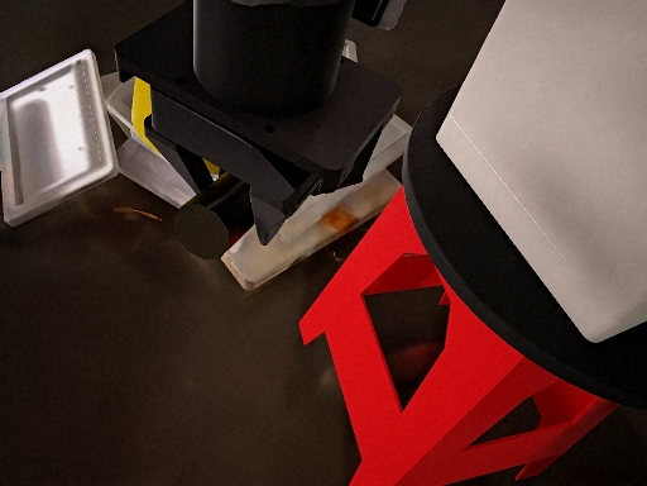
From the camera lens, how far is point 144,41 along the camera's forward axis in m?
0.213

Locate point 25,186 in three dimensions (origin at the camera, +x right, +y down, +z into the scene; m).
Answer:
(-0.550, -0.104, 0.993)

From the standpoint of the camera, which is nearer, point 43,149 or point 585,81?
point 585,81

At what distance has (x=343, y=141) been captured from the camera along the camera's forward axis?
20.2 cm

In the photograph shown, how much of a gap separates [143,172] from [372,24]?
822 mm

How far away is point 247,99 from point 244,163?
2.8 centimetres

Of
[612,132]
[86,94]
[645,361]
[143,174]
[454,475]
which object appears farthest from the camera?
[86,94]

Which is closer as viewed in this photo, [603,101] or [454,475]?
[603,101]

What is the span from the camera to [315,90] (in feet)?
0.657

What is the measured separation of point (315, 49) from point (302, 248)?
83.6cm

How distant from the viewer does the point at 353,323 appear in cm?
75.4

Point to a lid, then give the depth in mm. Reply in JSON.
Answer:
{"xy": [52, 117], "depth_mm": 1067}

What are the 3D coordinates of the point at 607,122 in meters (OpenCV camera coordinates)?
(0.184, -0.078, 0.349)

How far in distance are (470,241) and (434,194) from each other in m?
0.053

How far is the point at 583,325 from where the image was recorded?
40.3 cm

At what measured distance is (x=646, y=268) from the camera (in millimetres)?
348

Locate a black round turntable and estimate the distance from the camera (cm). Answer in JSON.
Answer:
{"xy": [618, 371], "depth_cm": 39.3}

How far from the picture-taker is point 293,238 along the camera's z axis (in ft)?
3.330

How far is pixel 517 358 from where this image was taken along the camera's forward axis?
1.529 feet
